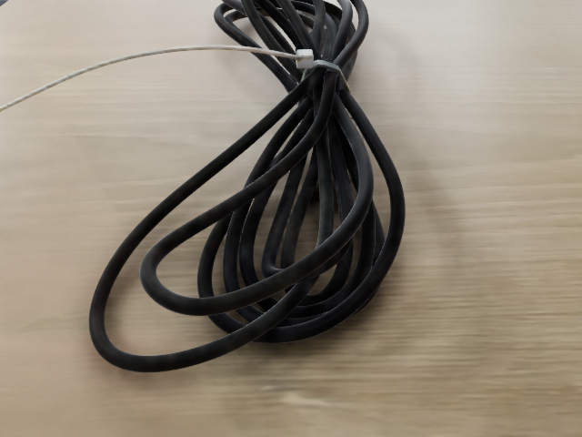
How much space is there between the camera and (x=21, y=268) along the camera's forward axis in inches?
12.06

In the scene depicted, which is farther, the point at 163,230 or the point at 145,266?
the point at 163,230

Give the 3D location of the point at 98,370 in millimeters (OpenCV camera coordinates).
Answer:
(-63, 50, 265)

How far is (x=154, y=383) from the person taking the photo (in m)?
0.260

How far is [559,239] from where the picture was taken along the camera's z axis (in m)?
0.313

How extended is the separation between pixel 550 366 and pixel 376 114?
16.7cm

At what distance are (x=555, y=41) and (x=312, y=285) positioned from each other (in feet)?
0.824

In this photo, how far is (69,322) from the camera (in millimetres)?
283

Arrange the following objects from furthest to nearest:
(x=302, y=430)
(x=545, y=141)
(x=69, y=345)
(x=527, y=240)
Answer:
(x=545, y=141) → (x=527, y=240) → (x=69, y=345) → (x=302, y=430)

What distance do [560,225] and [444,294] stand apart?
0.065 meters

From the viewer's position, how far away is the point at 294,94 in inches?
13.40

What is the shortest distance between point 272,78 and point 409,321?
0.606ft

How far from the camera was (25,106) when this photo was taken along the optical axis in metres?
0.403

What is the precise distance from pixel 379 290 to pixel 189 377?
0.076 m

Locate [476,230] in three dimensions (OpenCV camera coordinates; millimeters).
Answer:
(73, 5, 319)

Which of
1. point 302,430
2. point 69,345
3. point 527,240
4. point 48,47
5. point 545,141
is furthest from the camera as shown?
point 48,47

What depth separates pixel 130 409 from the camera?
0.252 meters

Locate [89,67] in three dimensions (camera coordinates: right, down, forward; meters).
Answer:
(-0.083, -0.062, 0.332)

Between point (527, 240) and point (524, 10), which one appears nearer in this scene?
point (527, 240)

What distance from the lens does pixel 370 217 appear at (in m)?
0.308

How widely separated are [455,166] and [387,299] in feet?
0.301

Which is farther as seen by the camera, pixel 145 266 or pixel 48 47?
pixel 48 47

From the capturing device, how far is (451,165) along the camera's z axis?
0.355 metres
